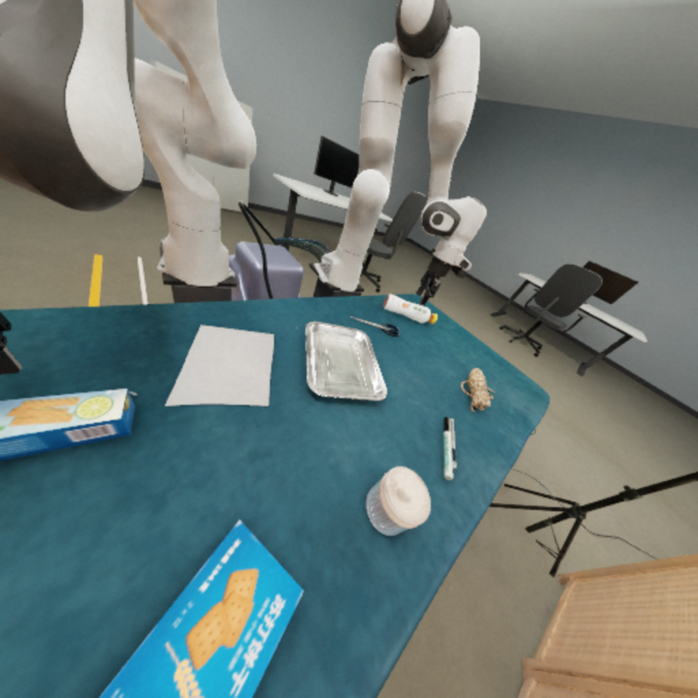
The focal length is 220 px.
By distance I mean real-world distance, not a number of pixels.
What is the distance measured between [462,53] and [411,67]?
0.129 m

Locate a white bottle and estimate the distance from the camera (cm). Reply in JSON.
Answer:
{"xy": [423, 311], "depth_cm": 87.7}

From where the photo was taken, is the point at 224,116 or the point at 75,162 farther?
the point at 224,116

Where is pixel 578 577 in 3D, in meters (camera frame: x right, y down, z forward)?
(1.024, 1.018, 0.995)

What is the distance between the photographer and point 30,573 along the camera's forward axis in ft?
0.693

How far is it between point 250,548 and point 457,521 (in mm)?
330

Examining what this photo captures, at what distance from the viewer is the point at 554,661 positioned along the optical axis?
737mm

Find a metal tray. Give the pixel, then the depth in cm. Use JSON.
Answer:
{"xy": [356, 376], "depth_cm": 55.3}

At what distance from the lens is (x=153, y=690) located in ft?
0.554

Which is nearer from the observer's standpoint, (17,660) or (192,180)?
(17,660)

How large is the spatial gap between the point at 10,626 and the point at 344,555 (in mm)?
304

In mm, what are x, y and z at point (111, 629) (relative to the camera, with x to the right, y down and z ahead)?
(-218, 256, 204)

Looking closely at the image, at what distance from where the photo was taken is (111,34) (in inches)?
6.17

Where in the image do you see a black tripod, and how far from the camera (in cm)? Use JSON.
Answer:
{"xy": [629, 494], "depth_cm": 78.2}

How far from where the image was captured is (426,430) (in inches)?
19.86

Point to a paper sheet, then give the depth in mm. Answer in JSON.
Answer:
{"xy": [209, 364], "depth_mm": 439}

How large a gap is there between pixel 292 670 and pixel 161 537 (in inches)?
7.51

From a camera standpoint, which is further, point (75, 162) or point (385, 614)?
point (385, 614)

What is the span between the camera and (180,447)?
1.064 ft

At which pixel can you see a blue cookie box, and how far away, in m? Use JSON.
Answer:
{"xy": [221, 612], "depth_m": 0.205}

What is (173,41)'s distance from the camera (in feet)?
1.129

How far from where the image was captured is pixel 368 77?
57.6 cm
